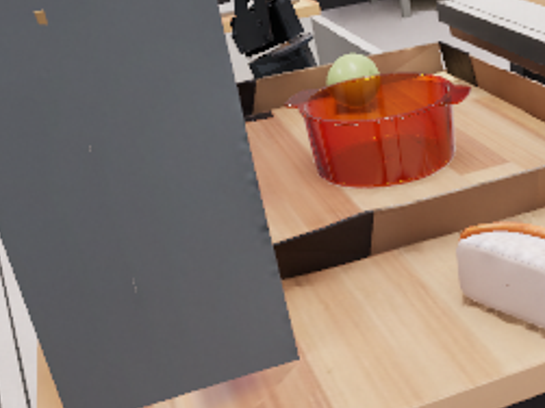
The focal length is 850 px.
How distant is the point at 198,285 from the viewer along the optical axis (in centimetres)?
29.9

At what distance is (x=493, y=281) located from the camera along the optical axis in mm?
305

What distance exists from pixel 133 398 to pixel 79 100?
10.3 cm

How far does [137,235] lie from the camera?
0.950ft

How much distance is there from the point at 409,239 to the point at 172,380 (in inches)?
5.05

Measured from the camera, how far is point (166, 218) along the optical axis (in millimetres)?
290

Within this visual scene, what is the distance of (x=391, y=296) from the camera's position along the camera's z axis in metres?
0.342

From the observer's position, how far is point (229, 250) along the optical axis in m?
0.297

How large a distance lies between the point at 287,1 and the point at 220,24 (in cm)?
43.4

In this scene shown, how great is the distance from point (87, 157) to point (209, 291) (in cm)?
6.0

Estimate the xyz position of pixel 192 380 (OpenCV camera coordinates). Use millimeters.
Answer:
(-27, 63, 308)

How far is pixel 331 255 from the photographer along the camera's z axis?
37.0cm

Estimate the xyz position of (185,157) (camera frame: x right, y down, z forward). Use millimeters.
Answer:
(-26, -14, 286)

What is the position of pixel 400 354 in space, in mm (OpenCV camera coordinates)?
(46, 55, 302)

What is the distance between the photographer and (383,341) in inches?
12.30

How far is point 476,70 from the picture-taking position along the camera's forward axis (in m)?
0.568
